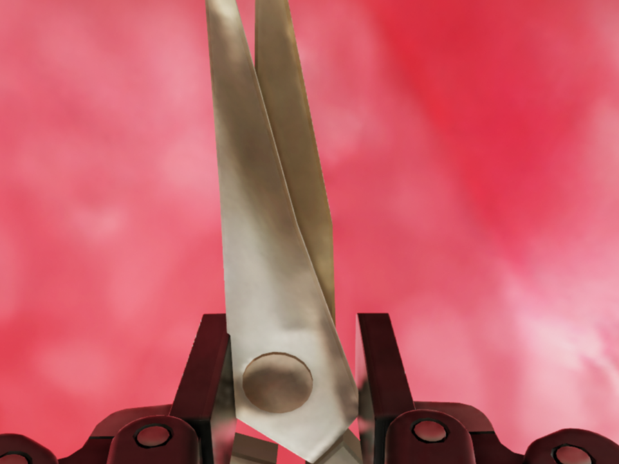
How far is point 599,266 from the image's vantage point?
0.162 metres

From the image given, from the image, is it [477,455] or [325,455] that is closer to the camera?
[477,455]

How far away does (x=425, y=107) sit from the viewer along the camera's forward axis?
0.151 m

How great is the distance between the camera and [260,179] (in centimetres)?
11.3

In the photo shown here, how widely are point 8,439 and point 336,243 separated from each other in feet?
0.303

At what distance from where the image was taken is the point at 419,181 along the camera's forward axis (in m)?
0.157

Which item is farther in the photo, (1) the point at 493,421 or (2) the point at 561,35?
(1) the point at 493,421

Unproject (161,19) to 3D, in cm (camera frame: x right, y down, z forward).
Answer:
(-3.3, -4.7, 14.5)

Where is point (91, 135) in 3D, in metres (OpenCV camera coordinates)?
(-0.052, -0.023, 0.154)

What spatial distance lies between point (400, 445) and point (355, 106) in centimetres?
8.6

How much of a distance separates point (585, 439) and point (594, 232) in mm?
83

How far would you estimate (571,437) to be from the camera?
8.8 cm

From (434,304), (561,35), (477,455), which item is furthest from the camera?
(434,304)

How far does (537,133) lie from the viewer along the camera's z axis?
15.2 centimetres

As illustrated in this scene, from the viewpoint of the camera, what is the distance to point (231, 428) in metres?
0.125

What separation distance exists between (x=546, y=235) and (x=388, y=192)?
41mm

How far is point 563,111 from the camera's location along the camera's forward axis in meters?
0.150
